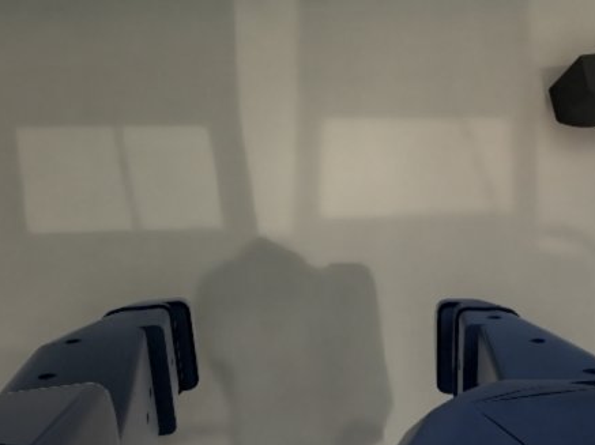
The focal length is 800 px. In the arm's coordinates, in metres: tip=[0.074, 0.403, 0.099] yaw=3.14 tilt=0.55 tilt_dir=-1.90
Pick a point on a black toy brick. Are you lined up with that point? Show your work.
Black toy brick: pixel (592, 79)
Going straight down, the gripper lands at: (306, 350)
Error right in the picture ≈ 0.053 m
Error up in the picture ≈ 0.051 m
Picture right, in the arm's axes = (cos(yaw), sin(yaw)) = (cos(3.14), sin(3.14)) = (-1.000, 0.002)
Picture up, in the arm's axes = (-sin(yaw), cos(yaw)) = (-0.002, -1.000)
Move = error right × picture right + error up × picture up = 0.053 × (-1.000, 0.002) + 0.051 × (-0.002, -1.000) = (-0.053, -0.051) m
New position = tip + move = (0.074, 0.403) + (-0.053, -0.051) = (0.021, 0.352) m
Length of the move = √((-0.053)² + (-0.051)²) = 0.074 m
Lined up (within 0.02 m)? 0.074 ≥ 0.02, so no
